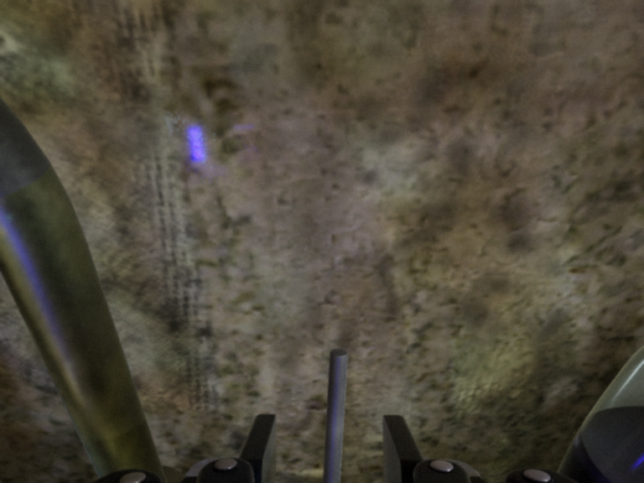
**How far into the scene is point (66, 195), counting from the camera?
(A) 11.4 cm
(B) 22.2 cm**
(A)

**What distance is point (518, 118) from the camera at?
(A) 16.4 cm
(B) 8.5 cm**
(A)

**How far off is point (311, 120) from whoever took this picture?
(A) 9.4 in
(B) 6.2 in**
(B)

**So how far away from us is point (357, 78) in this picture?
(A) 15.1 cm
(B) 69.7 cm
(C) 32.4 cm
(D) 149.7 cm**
(A)

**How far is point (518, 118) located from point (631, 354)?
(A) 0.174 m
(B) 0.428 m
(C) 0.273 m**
(A)

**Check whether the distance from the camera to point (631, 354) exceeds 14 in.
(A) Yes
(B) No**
(B)

